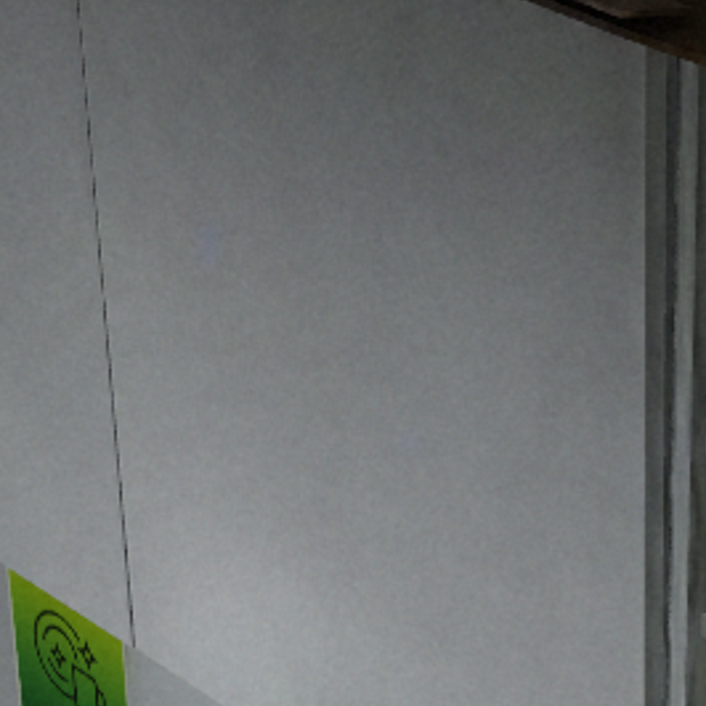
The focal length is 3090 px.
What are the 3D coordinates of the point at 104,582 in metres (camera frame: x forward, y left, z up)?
(2.549, 0.203, -0.188)

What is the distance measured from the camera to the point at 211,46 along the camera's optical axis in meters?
2.175

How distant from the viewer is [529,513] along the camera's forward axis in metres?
2.061

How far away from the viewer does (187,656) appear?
8.151 feet

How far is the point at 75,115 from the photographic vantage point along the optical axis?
7.709ft

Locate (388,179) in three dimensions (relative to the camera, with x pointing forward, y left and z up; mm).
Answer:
(2062, -24, 116)

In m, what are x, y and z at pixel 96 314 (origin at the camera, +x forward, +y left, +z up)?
(2.420, 0.199, 0.030)

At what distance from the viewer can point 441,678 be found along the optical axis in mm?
2208

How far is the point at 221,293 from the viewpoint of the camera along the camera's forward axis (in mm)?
2269

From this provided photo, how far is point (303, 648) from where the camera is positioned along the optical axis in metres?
2.341

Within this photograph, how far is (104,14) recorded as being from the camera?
2.269m

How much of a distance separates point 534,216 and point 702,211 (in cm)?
12.5

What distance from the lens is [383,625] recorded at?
224.5cm
